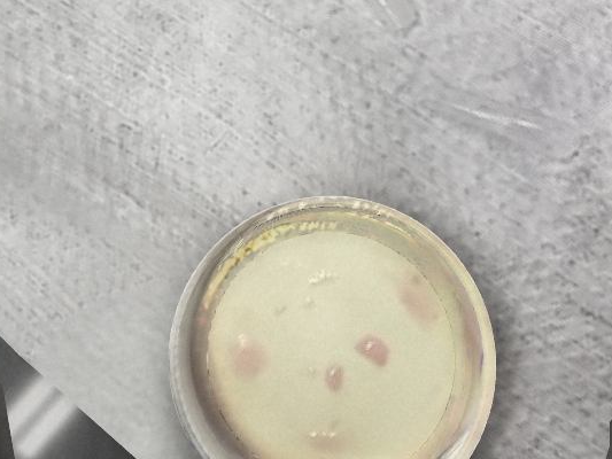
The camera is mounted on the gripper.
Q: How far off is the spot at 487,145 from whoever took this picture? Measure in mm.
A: approximately 142 mm
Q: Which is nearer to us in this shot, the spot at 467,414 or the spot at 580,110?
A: the spot at 467,414
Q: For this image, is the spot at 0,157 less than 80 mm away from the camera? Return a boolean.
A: false
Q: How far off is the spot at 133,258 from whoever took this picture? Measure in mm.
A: approximately 138 mm
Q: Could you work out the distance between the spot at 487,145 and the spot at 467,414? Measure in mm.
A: approximately 60 mm
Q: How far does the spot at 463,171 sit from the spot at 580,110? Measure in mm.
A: approximately 31 mm
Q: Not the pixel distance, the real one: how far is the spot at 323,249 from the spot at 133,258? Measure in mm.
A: approximately 43 mm
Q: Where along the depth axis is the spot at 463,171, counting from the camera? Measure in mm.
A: approximately 141 mm
